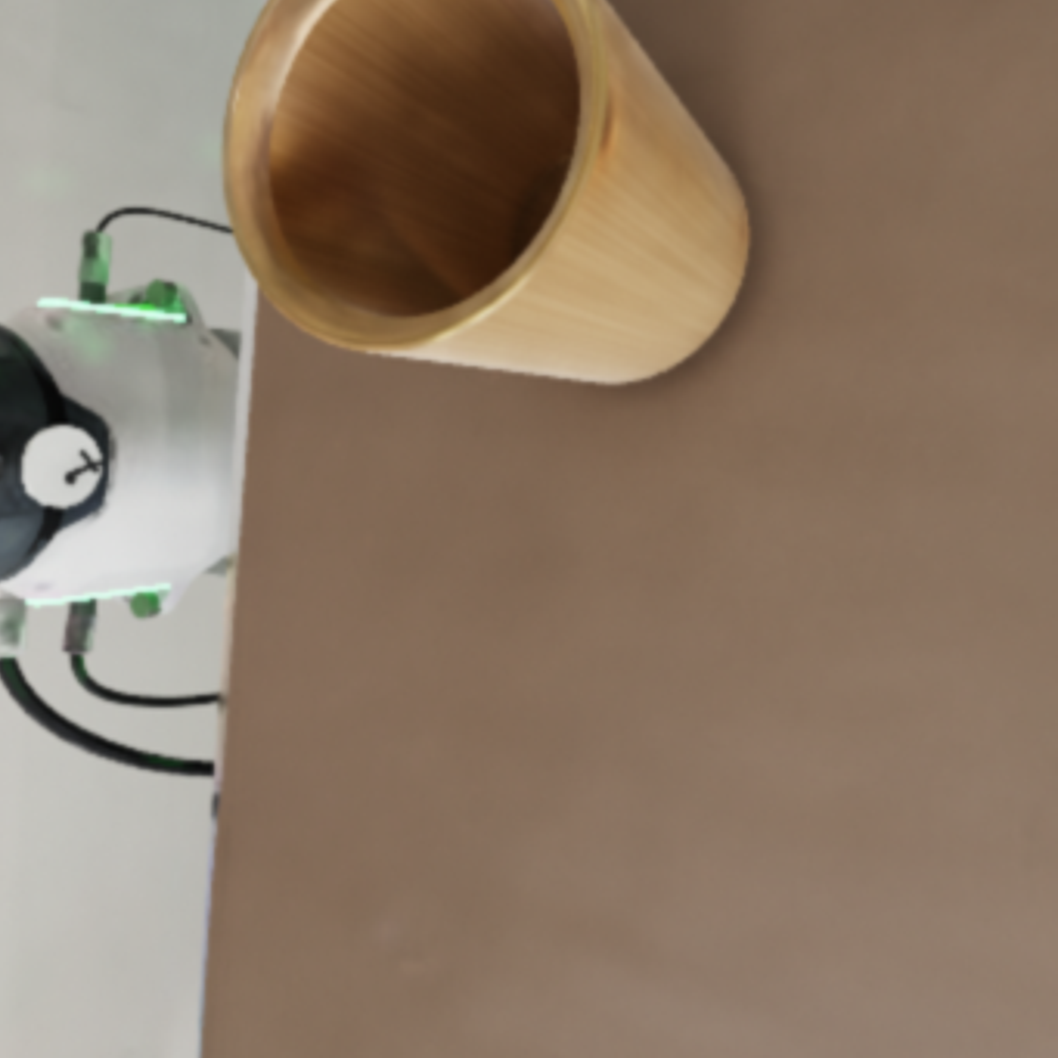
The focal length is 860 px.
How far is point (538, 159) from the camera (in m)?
0.26
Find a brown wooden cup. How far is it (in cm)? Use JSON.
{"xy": [529, 187], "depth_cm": 26.5}
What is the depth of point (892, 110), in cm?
24.3
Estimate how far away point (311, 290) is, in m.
0.17
